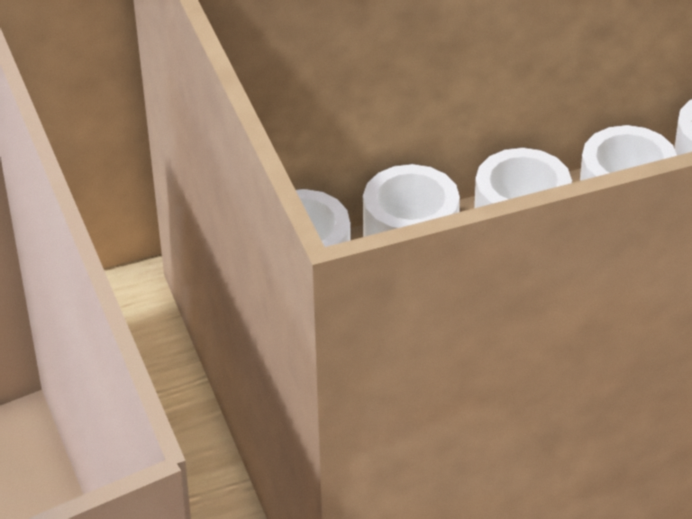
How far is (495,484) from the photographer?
35.0cm

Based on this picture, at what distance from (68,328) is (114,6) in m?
0.088

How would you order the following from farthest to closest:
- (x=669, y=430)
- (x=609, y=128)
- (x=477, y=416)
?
(x=609, y=128) > (x=669, y=430) > (x=477, y=416)

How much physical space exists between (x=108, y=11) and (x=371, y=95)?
0.201 feet

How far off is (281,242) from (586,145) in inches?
5.65

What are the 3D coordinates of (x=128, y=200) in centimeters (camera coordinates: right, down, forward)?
(-4.8, -1.3, 43.5)

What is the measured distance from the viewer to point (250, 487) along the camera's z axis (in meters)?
0.401

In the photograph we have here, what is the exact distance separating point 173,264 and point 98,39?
53 millimetres

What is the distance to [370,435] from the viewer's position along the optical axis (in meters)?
0.329

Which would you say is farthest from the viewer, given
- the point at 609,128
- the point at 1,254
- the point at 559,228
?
the point at 609,128

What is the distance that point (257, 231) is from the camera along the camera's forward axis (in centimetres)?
33.1

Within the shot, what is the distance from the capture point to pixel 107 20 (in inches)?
15.78

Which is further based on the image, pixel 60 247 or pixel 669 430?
pixel 669 430

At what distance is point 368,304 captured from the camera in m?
0.307

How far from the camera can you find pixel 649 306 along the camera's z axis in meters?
0.332

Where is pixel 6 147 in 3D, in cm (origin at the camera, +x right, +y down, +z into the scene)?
(-6.1, -2.0, 35.4)

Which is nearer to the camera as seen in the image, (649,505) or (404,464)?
(404,464)

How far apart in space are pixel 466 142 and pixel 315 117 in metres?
0.040

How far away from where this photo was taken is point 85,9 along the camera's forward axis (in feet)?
1.303

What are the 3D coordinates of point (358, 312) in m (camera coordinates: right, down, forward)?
(0.002, 0.008, 0.308)

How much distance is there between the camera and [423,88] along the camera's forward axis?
0.429 m
